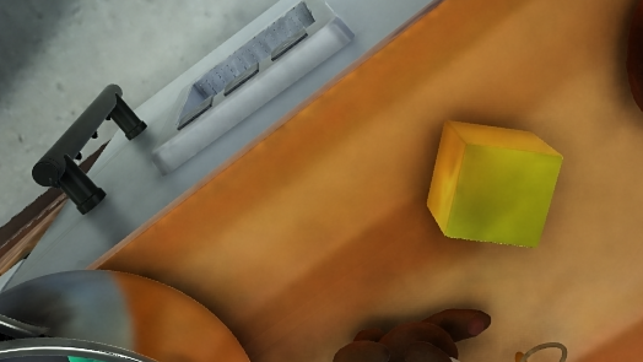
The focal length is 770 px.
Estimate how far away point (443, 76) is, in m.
0.242
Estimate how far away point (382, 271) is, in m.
0.267
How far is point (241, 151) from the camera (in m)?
0.256
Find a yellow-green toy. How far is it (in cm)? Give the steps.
Pixel: (492, 201)
Edges: (433, 176), (553, 193)
Size in pixels = sqrt((553 - 433)^2 + (193 - 176)^2) = 121 px
Actual size ≈ 3.8 cm
Distance = focal length * actual size / size in pixels = 770 * 3.8 / 121 = 24.2 cm
